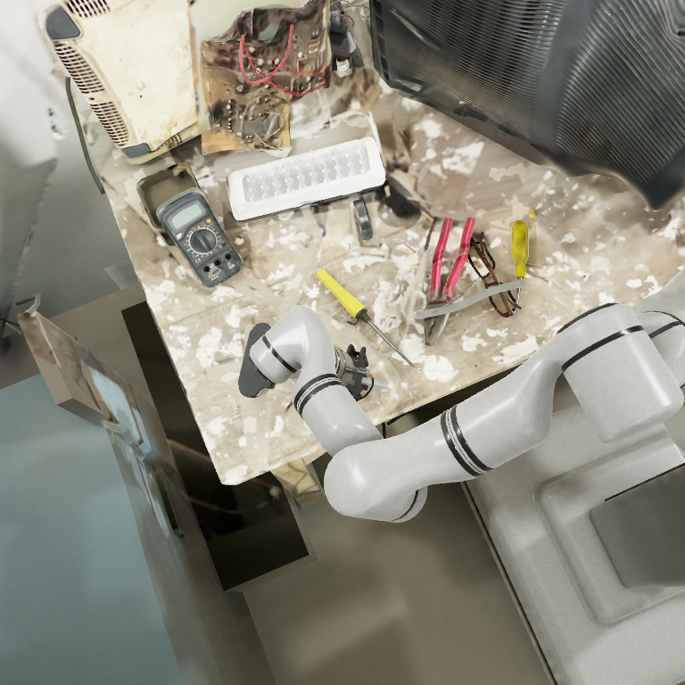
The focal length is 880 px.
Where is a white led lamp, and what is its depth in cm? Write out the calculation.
Position in the image: (246, 201)
Edge pixels: (229, 199), (380, 160)
Size in pixels = √((380 - 229)² + (199 - 160)²) = 156 px
Physical size ≈ 25.0 cm
Depth = focal length × physical size / size in pixels = 880 × 25.0 / 156 = 141.0 cm
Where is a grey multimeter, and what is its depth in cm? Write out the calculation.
Position in the image: (196, 240)
Edge pixels: (174, 196), (225, 280)
Size in pixels = √((225 - 174)² + (280 - 196)²) = 98 px
Physical size ≈ 15.4 cm
Depth = focal length × physical size / size in pixels = 880 × 15.4 / 98 = 138.3 cm
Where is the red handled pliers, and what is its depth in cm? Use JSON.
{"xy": [465, 242], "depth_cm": 135.9}
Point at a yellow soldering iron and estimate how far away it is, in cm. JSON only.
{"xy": [334, 289], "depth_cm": 136.8}
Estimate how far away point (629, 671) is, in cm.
160.7
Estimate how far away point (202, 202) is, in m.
1.319
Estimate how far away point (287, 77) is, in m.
1.370
